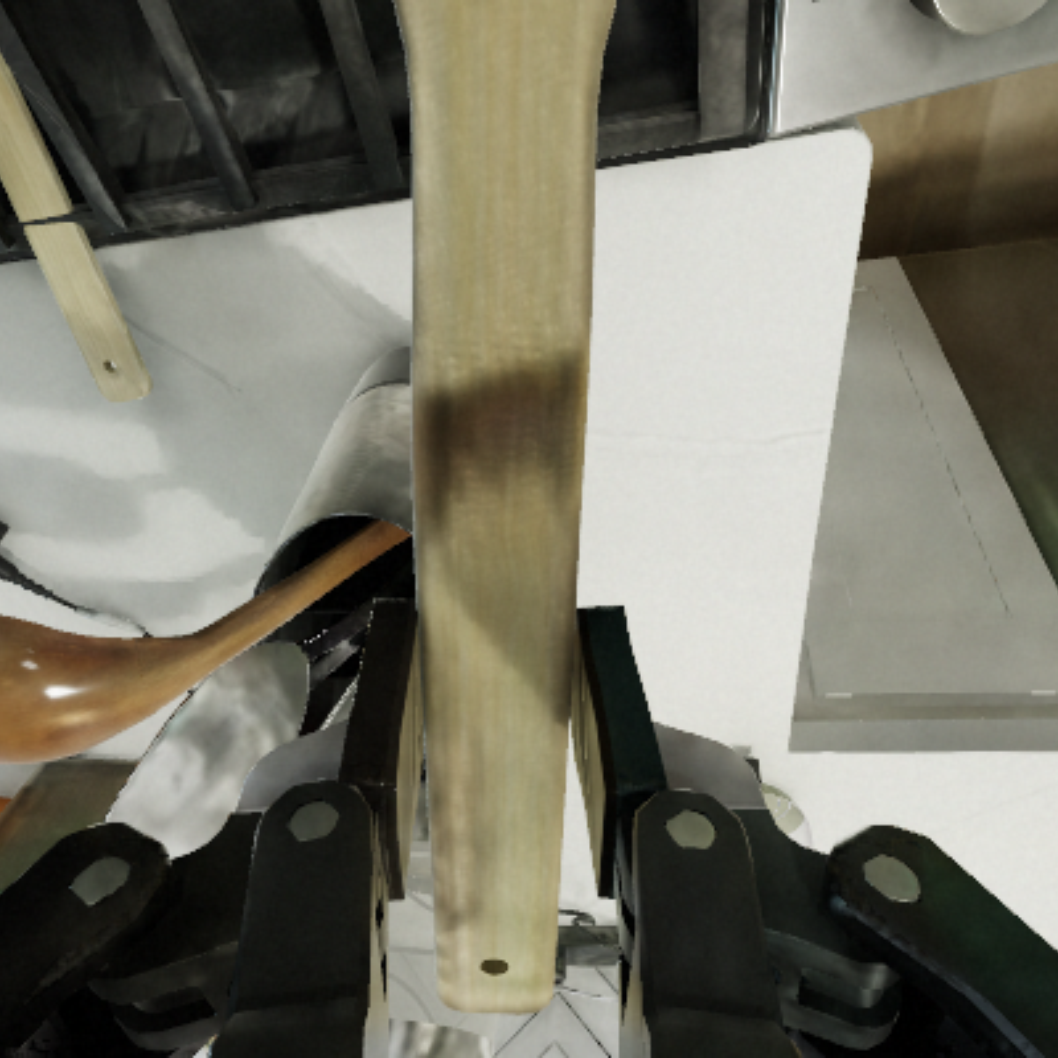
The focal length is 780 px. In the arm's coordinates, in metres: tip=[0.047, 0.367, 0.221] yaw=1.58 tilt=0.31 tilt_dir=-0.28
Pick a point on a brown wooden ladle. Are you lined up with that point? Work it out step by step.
Brown wooden ladle: pixel (14, 710)
Spot straight below the gripper: (559, 78)
Gap right in the image ≈ -0.151 m
Gap up in the image ≈ -0.109 m
Image right, in the arm's axes = (cos(yaw), sin(yaw)) = (cos(1.58), sin(1.58)) = (-0.009, 1.000)
Image up, in the arm's axes = (-sin(yaw), cos(yaw)) = (-1.000, -0.009)
Move = gap right × image right + gap up × image up = -0.151 × (-0.009, 1.000) + (-0.109) × (-1.000, -0.009) = (0.110, -0.150) m
New position = tip + move = (0.047, 0.367) + (0.110, -0.150) = (0.157, 0.217) m
Length of the move = √(0.110² + (-0.150)²) = 0.186 m
Lined up (within 0.02 m)? 0.186 ≥ 0.02, so no
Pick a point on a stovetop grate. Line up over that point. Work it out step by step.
Stovetop grate: pixel (263, 191)
Spot straight below the gripper: (559, 78)
Gap right in the image ≈ -0.112 m
Gap up in the image ≈ -0.033 m
Image right, in the arm's axes = (cos(yaw), sin(yaw)) = (cos(1.58), sin(1.58)) = (-0.009, 1.000)
Image up, in the arm's axes = (-sin(yaw), cos(yaw)) = (-1.000, -0.009)
Move = gap right × image right + gap up × image up = -0.112 × (-0.009, 1.000) + (-0.033) × (-1.000, -0.009) = (0.034, -0.112) m
New position = tip + move = (0.047, 0.367) + (0.034, -0.112) = (0.081, 0.255) m
Length of the move = √(0.034² + (-0.112)²) = 0.117 m
Already lined up (within 0.02 m)? 0.117 ≥ 0.02, so no
